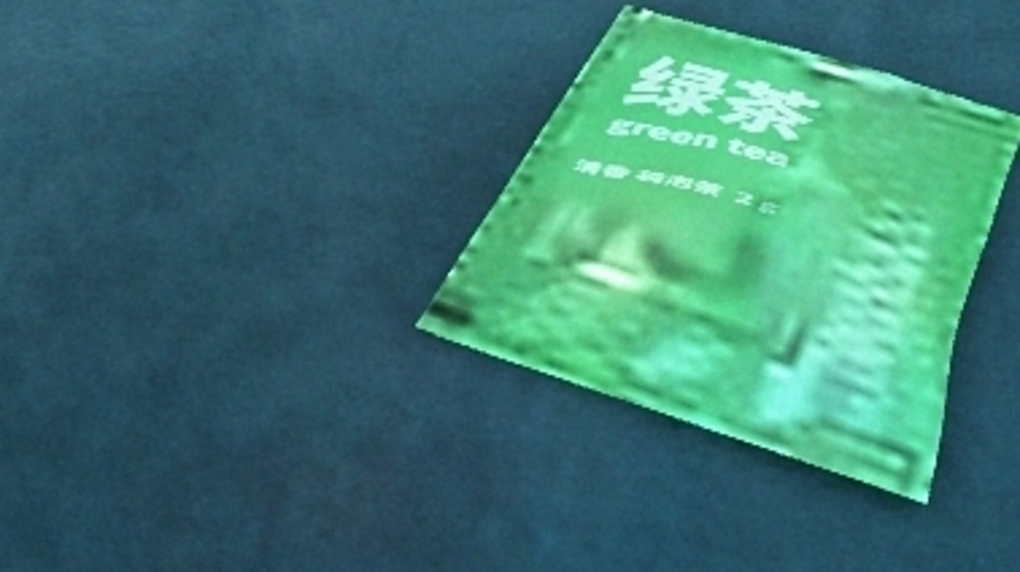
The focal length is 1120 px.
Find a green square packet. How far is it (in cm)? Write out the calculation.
Location: (635, 206)
Opposite edges: (525, 156), (963, 307)
Span in the image = sqrt((963 - 525)^2 + (307 - 156)^2) = 463 px
Real span: about 8.4 cm
Depth = focal length * real span / span in the image = 1120 * 8.4 / 463 = 20.3 cm
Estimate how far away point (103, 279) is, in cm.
21.0
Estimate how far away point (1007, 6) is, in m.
0.254
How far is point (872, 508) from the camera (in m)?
0.171
